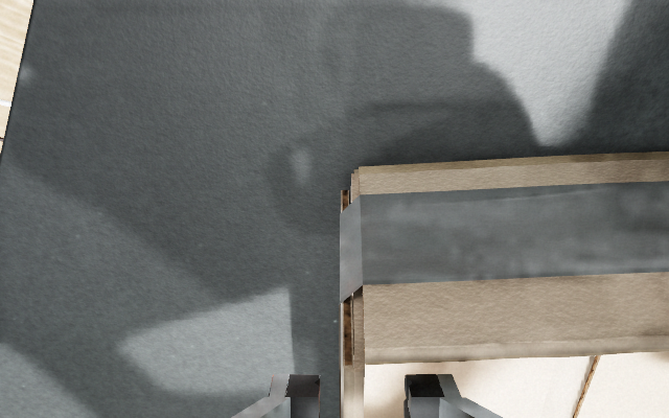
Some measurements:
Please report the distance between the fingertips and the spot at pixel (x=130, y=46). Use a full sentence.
From the fingertips, the distance to the spot at pixel (x=130, y=46) comes to 14.3 centimeters.

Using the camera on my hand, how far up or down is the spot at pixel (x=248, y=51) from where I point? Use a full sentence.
Viewed through the wrist-mounted camera, the spot at pixel (x=248, y=51) is displaced vertically from the gripper's boresight by 10.7 centimeters up.

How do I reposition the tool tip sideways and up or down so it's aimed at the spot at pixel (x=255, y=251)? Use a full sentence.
Pointing the fingers straight at the spot at pixel (x=255, y=251) calls for a shift of 4.3 centimeters to the left and 2.3 centimeters up.

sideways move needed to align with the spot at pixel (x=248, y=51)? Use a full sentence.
Taken left-right from the claw, the spot at pixel (x=248, y=51) is located 3.9 centimeters to the left.

